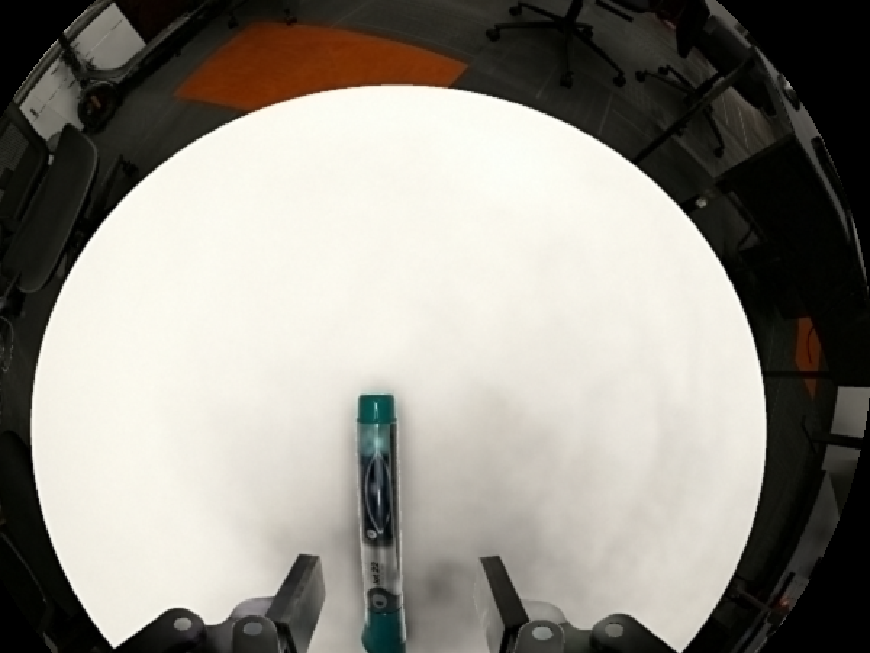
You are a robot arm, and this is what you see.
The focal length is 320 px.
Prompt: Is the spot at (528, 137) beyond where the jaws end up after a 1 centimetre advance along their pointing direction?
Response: Yes

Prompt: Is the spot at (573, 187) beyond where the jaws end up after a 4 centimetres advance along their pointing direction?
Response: No

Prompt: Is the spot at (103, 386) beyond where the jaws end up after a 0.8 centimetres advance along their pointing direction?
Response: Yes

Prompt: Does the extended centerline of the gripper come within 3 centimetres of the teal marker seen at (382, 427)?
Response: No

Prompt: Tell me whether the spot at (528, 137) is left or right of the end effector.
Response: Right

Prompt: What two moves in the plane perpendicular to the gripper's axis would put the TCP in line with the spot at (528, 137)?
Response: Right: 6.4 centimetres, up: 19.1 centimetres

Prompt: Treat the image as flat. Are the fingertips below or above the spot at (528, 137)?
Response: Below

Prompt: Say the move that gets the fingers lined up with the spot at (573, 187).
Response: Right: 8.4 centimetres, up: 16.3 centimetres

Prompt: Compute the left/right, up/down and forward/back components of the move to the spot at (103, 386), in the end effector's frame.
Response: Left: 16.5 centimetres, up: 6.4 centimetres, forward: 1.9 centimetres

